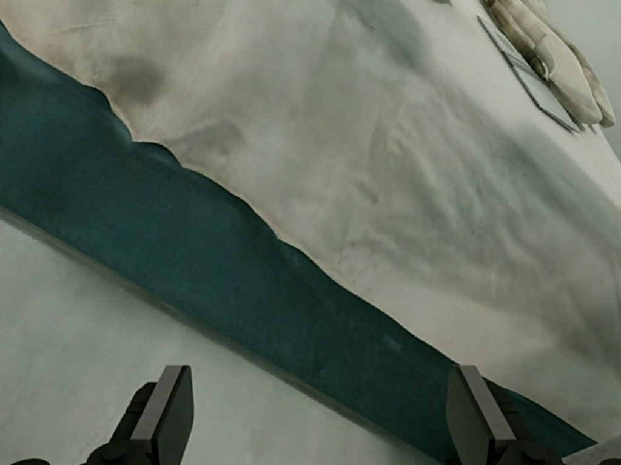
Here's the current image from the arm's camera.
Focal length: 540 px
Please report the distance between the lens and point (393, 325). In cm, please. Approximately 63.7 centimetres.
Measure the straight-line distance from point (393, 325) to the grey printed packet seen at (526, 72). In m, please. I get 0.395 metres.
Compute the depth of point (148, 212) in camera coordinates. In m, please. Approximately 0.577 metres.
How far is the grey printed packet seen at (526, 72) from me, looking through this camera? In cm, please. 73.9 centimetres.
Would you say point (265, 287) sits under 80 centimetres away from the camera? Yes
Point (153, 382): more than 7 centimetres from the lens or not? Yes
